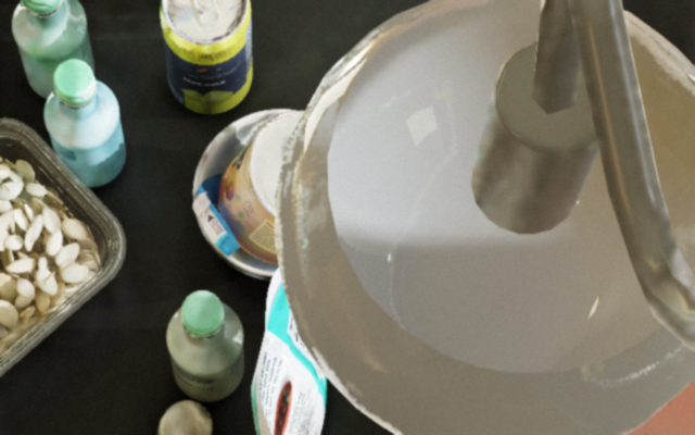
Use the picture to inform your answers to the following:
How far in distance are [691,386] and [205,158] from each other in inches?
13.70

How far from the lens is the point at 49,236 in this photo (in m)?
1.65

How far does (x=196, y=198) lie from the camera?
1.62 metres

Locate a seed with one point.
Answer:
(20,266)

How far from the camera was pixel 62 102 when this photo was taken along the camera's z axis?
5.167 ft

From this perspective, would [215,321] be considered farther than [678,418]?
No

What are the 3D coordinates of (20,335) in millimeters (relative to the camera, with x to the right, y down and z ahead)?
(-214, 77, 1651)

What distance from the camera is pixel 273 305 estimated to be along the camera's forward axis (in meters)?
1.51

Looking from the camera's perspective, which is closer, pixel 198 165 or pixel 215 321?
pixel 215 321

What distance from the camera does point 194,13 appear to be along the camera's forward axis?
1.60 meters

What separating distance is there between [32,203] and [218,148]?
0.419 feet

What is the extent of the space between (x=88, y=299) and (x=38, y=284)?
39 millimetres

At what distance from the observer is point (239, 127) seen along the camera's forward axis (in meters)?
1.66

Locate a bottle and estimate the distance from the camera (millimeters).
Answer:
[223, 361], 1577 millimeters

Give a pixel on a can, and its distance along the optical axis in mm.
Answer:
[193,75], 1647 mm

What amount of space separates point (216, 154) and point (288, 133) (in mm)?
65

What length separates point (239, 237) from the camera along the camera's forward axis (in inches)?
64.67

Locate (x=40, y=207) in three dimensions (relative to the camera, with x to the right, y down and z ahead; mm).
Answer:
(-201, -7, 1655)

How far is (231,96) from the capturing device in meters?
1.70
